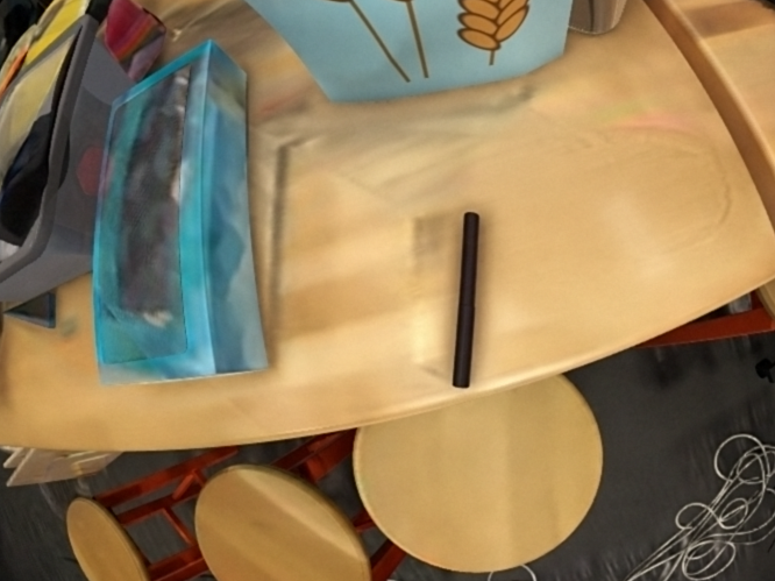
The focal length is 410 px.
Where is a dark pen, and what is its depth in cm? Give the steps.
Position in the image: (466, 284)
Edge pixels: (461, 387), (473, 211)
Size in the image = √((473 - 461)² + (387 - 211)²) = 176 px
Actual size ≈ 8.7 cm
Distance from the camera = focal length · actual size / size in the image = 410 · 8.7 / 176 = 20.3 cm
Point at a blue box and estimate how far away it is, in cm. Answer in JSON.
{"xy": [182, 115], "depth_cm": 22.0}
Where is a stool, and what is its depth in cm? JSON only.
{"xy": [115, 565], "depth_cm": 51.6}
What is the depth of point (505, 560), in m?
0.409
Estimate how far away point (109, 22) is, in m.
0.252
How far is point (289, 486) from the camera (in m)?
0.497
